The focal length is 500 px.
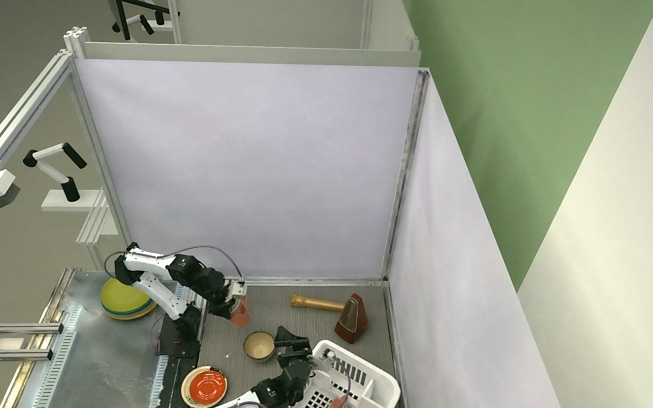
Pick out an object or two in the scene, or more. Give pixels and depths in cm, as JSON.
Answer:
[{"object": "orange-red saucer", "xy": [202, 394], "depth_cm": 167.3}, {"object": "golden-brown cylinder", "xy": [295, 301], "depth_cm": 193.5}, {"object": "brown metronome", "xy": [360, 328], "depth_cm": 184.7}]

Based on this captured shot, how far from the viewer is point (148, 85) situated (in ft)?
4.952

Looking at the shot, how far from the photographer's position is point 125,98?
5.040 feet

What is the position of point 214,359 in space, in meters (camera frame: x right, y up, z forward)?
(-0.403, -0.556, 1.782)

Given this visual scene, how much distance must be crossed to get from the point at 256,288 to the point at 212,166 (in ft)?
1.875

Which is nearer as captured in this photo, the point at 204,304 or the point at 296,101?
the point at 296,101

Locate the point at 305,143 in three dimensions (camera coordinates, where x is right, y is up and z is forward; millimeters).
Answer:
(-71, 205, 1670)

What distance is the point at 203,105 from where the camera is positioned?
1560 millimetres

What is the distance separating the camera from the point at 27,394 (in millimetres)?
1655

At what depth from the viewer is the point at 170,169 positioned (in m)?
1.728

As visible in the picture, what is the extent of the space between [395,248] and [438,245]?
627mm

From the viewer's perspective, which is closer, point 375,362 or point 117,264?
point 117,264

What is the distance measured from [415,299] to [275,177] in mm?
637

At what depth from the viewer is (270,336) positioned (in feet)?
5.899

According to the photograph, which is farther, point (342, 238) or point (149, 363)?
point (342, 238)

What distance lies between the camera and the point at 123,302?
1.893 m

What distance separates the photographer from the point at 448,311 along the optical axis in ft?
4.194

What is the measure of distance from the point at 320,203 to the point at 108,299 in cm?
88.5
